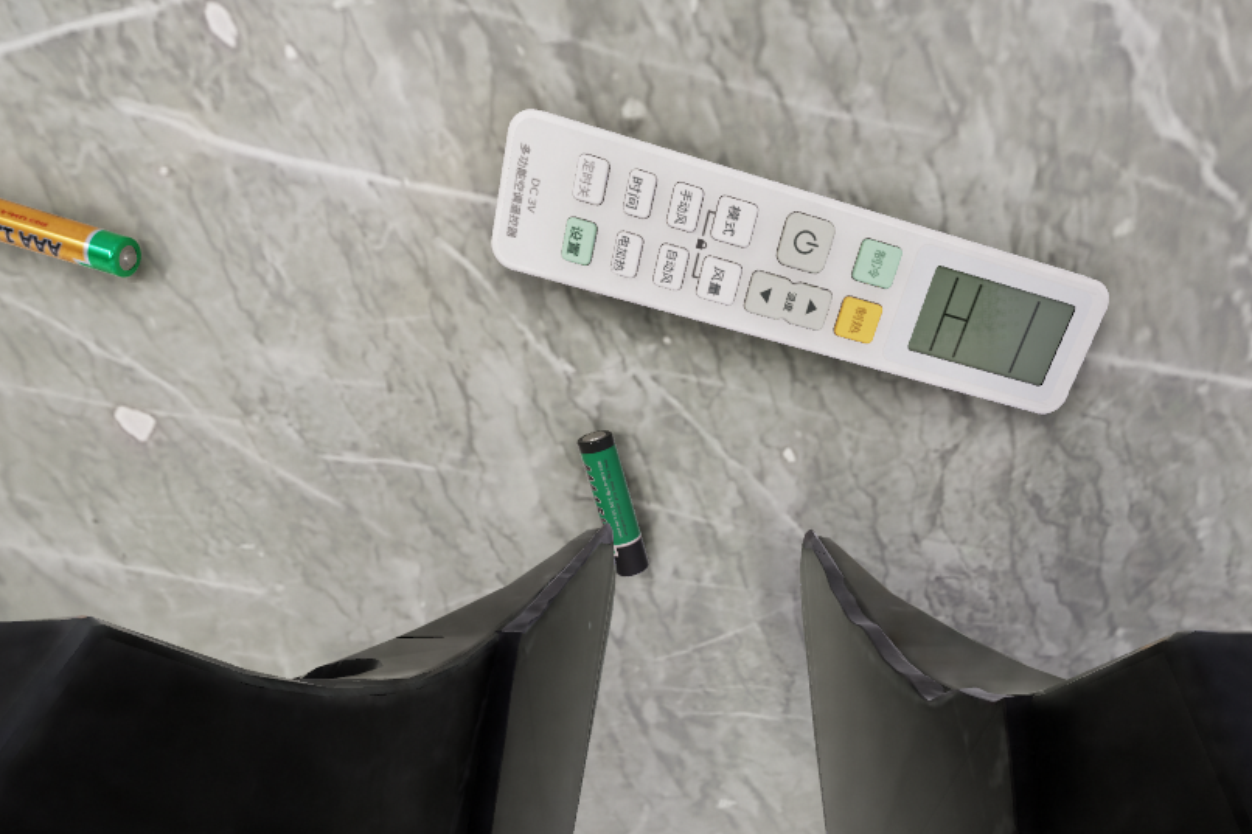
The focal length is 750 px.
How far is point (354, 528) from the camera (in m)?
0.223
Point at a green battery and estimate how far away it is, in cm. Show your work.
Location: (611, 508)
Edges: (592, 432), (635, 574)
Span in the image = sqrt((635 - 592)^2 + (574 - 432)^2) = 148 px
Actual span: about 4.4 cm
Depth = focal length * actual span / span in the image = 750 * 4.4 / 148 = 22.3 cm
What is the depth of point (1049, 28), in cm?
18.0
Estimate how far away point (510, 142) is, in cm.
16.7
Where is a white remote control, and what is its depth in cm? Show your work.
Location: (705, 216)
Edges: (500, 182), (1084, 357)
Span in the image = sqrt((1084 - 500)^2 + (357 - 182)^2) = 610 px
Actual span: about 14.8 cm
Depth = focal length * actual span / span in the image = 750 * 14.8 / 610 = 18.2 cm
